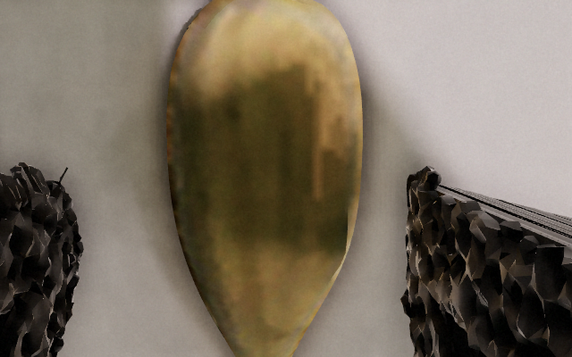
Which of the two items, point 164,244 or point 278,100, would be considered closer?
point 278,100

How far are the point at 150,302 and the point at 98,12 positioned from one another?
50 mm

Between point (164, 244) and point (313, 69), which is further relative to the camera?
point (164, 244)

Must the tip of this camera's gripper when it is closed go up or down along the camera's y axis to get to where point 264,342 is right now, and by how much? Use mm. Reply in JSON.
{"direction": "down", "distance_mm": 21}

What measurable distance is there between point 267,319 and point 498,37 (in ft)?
0.18

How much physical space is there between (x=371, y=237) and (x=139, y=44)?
47 millimetres

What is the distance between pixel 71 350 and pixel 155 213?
0.111 ft

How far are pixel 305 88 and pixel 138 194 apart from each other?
34mm

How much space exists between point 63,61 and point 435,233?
0.06 metres

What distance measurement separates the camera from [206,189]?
9.5cm

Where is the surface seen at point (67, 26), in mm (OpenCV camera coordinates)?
(-31, -21, 92)

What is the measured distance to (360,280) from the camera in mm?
112

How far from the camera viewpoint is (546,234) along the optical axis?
5.2 centimetres

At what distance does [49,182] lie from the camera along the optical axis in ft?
0.29

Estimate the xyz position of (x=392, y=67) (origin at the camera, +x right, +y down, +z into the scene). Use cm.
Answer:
(1.5, -1.6, 9.5)

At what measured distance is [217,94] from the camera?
0.289 ft

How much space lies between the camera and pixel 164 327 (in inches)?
4.61

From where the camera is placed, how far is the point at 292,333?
0.358 feet

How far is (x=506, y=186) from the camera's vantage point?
104 millimetres

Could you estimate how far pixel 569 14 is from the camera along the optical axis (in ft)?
0.30

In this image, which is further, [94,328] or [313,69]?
[94,328]

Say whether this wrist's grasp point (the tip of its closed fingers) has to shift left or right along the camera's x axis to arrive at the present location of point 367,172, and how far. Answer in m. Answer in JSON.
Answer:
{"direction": "right", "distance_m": 0.020}

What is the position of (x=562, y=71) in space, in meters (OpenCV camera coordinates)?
(0.040, -0.015, 0.095)

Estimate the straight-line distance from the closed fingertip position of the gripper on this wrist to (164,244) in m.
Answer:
0.02

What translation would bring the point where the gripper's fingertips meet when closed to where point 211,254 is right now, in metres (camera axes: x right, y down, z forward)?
(-0.004, 0.005, 0.004)
